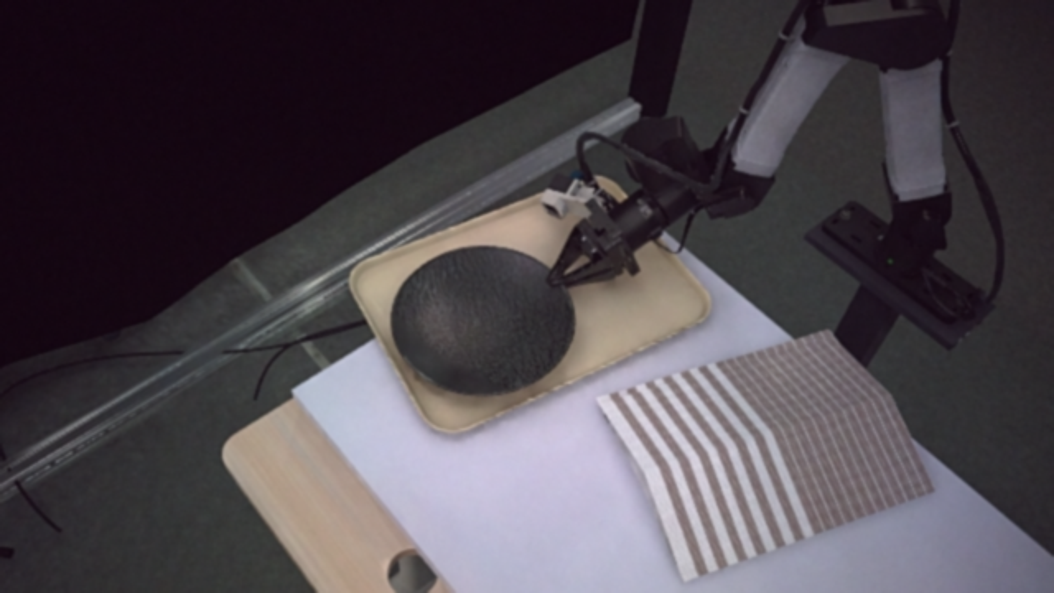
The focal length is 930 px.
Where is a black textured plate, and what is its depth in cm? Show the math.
Position in the image: (465, 330)
Opposite edges: (390, 321), (575, 321)
Size in pixels = 575 − 390 = 185 px
True size ≈ 20.9 cm
Distance = focal length × true size / size in pixels = 930 × 20.9 / 185 = 105.1 cm
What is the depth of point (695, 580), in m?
0.923
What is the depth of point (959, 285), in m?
1.142
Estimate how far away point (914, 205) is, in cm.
104.9
